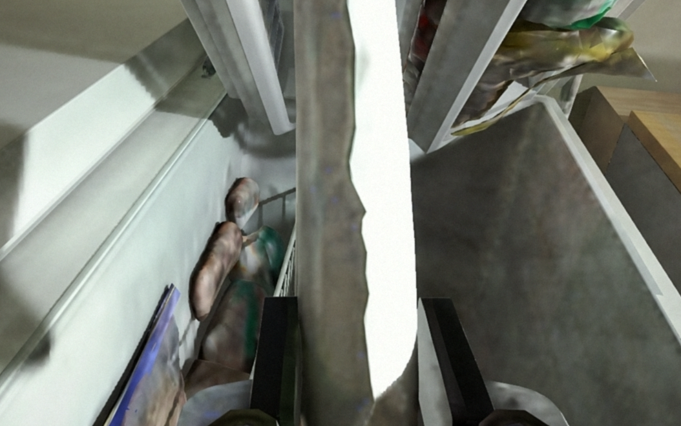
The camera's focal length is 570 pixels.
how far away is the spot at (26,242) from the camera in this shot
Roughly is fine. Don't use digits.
forty-two centimetres
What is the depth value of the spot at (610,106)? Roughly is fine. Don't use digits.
eighty-two centimetres
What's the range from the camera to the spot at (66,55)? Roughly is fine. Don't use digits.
fifty-three centimetres
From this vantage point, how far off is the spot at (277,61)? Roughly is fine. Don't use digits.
sixty-six centimetres
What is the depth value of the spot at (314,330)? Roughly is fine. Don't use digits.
ten centimetres
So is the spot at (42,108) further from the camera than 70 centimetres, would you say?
no
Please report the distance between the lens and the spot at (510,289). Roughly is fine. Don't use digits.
seventy-eight centimetres
